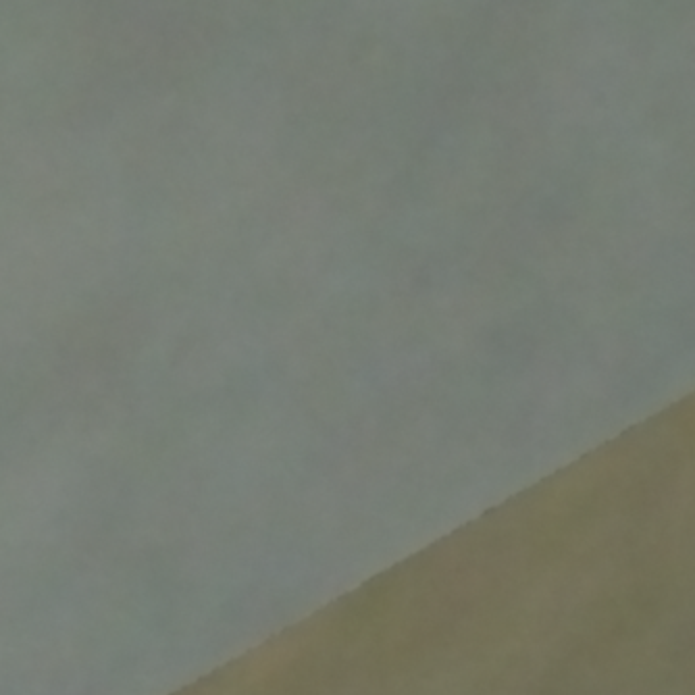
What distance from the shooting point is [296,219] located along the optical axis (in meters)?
0.64

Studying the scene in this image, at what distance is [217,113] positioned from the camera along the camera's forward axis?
1.994 ft

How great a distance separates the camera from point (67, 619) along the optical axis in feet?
2.20

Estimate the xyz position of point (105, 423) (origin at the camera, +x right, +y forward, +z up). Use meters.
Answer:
(-0.041, 0.641, -0.013)

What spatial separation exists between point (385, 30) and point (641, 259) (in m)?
0.12

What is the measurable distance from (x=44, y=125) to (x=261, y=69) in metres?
0.04

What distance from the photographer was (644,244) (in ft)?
2.36

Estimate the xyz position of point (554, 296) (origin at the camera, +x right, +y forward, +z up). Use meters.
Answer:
(0.039, 0.710, 0.010)

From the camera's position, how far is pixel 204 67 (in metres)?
0.60

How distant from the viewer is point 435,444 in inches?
28.16

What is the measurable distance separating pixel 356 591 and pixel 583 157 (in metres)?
0.10

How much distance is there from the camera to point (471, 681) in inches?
30.81

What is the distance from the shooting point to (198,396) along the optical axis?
654mm

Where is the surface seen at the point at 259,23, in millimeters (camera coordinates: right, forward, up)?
(-14, 600, 51)

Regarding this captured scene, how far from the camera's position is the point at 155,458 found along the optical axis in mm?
657
